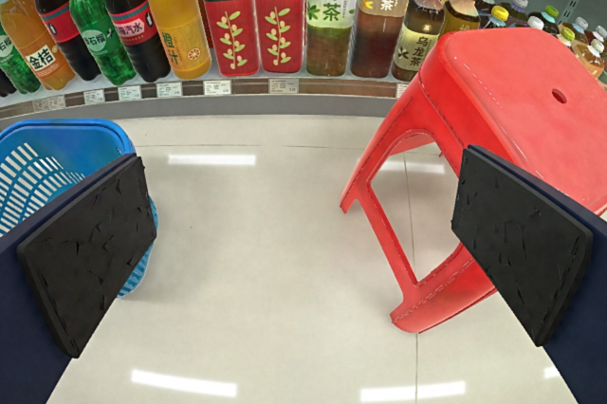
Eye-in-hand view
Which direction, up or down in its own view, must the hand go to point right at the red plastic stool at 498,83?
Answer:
up
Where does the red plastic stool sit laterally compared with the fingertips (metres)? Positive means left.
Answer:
-0.208
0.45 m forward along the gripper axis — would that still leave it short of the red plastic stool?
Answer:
No
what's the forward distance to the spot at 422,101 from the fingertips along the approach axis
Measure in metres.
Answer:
0.307
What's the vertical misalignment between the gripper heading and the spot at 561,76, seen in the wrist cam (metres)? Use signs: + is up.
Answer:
+0.055
